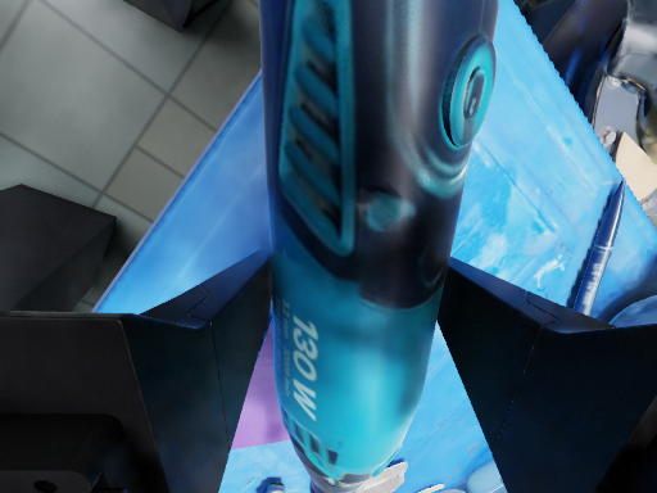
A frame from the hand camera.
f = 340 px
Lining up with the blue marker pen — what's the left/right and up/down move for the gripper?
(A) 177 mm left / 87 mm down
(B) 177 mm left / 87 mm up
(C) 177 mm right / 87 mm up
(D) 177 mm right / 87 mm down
D
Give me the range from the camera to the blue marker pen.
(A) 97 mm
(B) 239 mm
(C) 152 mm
B
